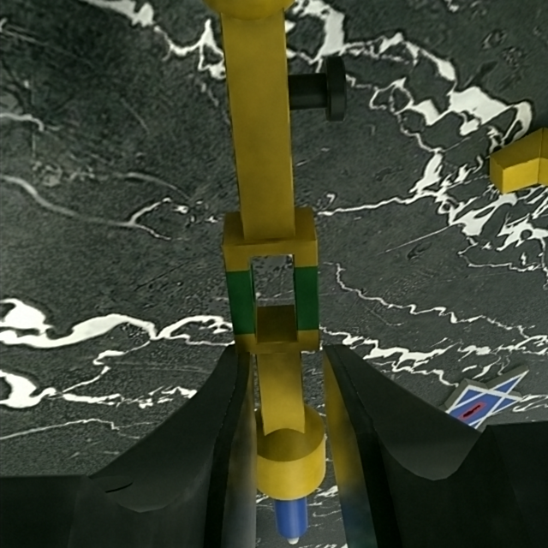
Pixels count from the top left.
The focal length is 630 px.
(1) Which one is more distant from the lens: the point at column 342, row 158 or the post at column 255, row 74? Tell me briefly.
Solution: The point at column 342, row 158 is farther.
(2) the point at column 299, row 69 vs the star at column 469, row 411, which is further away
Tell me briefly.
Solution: The star at column 469, row 411 is further away.
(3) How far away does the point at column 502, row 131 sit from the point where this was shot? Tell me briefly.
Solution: It's roughly 24.8 cm from the lens.
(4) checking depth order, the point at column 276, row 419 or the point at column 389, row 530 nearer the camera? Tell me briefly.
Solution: That's the point at column 389, row 530.
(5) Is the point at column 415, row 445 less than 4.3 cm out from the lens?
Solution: nope
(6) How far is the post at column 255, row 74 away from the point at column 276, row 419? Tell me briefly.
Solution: ~8.1 cm
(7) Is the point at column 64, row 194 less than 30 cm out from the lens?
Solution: yep
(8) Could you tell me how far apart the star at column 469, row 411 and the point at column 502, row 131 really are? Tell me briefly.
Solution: Roughly 28.6 cm in a straight line.
